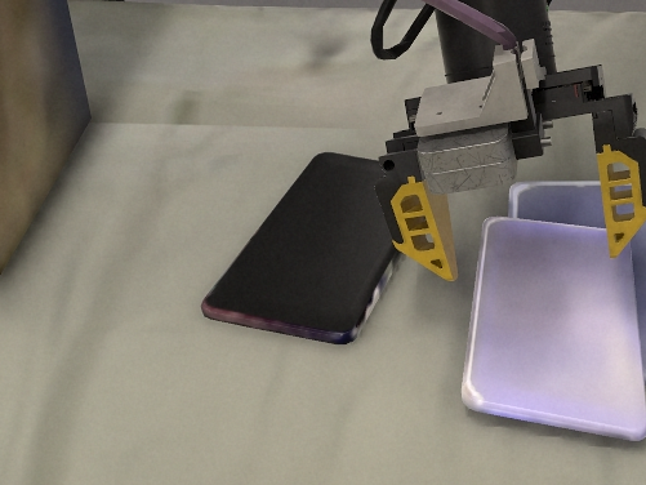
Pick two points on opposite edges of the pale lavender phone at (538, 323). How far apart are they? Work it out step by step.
Actual size ≈ 9.1 cm
Endpoints: (470, 315), (639, 337)
Apparent size = √((639 - 470)² + (337 - 315)²) = 170 px
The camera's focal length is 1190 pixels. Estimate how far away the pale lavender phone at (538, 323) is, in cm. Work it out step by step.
Depth = focal length × actual size / apparent size = 1190 × 9.1 / 170 = 63.7 cm
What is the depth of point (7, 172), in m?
0.714
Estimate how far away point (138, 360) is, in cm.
65.5
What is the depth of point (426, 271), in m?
0.711
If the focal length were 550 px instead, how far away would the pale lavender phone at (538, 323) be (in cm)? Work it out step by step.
Depth = focal length × actual size / apparent size = 550 × 9.1 / 170 = 29.4 cm
